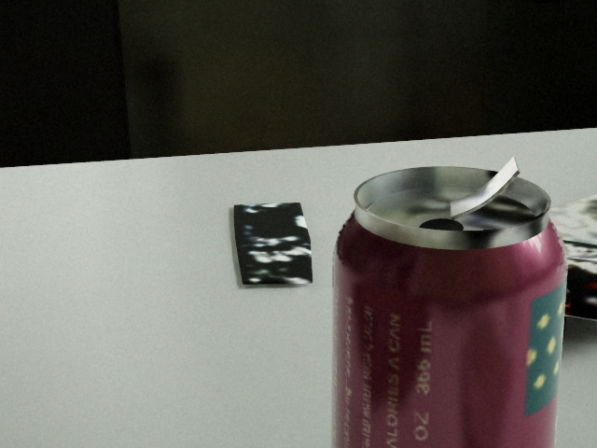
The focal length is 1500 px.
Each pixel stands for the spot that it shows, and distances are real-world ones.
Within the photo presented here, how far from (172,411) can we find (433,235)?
0.678 ft

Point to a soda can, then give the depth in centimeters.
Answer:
(467, 307), 39.3 centimeters

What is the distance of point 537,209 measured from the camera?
16.67 inches

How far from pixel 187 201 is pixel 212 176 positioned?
0.133 feet

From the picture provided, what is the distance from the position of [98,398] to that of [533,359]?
0.23 metres

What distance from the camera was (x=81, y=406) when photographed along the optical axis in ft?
1.89

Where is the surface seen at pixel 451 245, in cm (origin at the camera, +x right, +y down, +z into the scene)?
(4.0, 0.6, 39.4)

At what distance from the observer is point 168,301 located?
67.0 centimetres

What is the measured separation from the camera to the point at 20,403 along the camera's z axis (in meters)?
0.58

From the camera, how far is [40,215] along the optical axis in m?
0.78

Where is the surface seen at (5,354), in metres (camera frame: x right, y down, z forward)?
(-0.121, 0.054, 0.624)

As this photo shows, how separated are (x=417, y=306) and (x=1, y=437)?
0.22 meters

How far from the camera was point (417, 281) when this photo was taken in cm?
39.4

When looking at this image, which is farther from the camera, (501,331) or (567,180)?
(567,180)

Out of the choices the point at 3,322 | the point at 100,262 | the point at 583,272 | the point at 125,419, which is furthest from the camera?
the point at 100,262

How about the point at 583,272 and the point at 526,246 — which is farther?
the point at 583,272

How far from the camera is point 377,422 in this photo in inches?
16.27

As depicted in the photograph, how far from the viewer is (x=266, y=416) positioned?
563 mm
